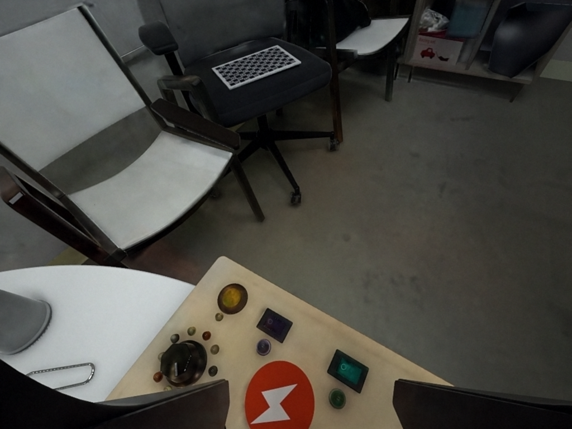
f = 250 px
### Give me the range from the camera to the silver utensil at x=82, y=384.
It's 19.1 centimeters away.

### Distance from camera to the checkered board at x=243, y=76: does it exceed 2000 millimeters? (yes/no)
no

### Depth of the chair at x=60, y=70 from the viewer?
About 77.3 centimeters from the camera.

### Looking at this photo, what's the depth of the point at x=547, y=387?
About 72.0 centimeters.

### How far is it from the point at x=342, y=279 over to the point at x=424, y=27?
Around 156.6 centimeters, point to point.

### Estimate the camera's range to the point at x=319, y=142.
It's about 146.0 centimeters away.

